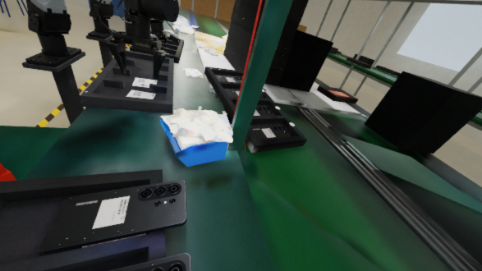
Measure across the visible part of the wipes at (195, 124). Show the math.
Real size: about 14.5 cm
Edge pixels: (166, 123), (230, 127)
Apparent size = sqrt((230 - 166)^2 + (127 - 123)^2) = 64 px
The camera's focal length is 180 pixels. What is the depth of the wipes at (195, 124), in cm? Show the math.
Depth = focal length * real size / apparent size = 180 * 14.5 / 64 = 40.8 cm
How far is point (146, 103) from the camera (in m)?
0.517
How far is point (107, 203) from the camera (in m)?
0.269
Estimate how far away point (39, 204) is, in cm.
26.4
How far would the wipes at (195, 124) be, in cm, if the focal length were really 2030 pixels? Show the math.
Depth = focal length * real size / apparent size = 2030 * 14.5 / 64 = 459.9 cm
